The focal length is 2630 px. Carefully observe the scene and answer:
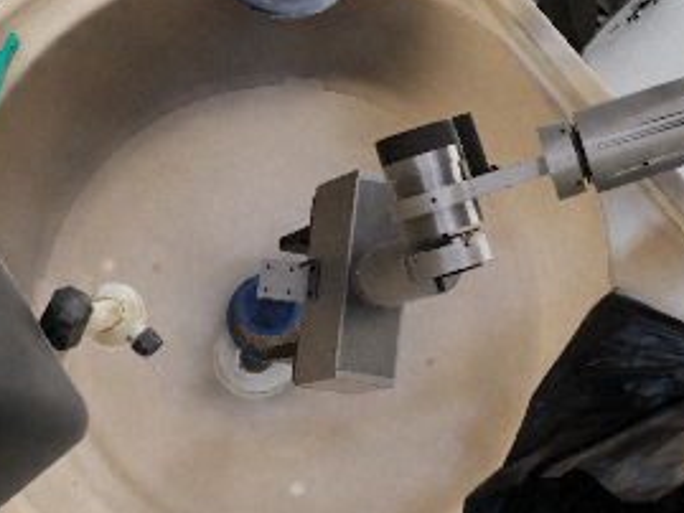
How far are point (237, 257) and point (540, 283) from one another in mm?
240

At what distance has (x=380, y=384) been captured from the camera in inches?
68.95

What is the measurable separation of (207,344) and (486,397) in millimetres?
221

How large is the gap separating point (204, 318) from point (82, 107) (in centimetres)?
20.3

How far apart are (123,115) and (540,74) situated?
1.131 ft

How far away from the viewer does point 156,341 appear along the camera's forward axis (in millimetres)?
1559

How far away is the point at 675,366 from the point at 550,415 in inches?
3.58

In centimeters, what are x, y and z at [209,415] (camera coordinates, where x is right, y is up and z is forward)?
(-10.1, -12.2, 202.3)

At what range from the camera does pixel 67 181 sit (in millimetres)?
2001

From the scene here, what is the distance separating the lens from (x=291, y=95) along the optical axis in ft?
6.69

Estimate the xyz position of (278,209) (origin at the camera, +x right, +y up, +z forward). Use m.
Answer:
(-0.049, 0.037, 2.046)

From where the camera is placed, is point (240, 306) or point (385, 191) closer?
point (385, 191)

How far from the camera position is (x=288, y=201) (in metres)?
2.05

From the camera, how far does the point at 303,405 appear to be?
202.7 cm

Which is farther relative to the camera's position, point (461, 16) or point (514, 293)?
point (514, 293)

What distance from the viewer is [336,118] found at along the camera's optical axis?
204.5 cm

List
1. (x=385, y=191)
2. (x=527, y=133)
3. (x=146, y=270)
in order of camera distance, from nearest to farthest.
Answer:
(x=385, y=191), (x=527, y=133), (x=146, y=270)

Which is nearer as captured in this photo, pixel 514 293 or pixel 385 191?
pixel 385 191

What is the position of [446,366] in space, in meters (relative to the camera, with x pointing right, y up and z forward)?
(0.080, -0.085, 2.019)

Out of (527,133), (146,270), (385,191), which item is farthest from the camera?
(146,270)

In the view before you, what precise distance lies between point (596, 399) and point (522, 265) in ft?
0.74

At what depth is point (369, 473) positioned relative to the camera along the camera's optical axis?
200.4cm

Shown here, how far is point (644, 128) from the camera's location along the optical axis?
5.247 feet
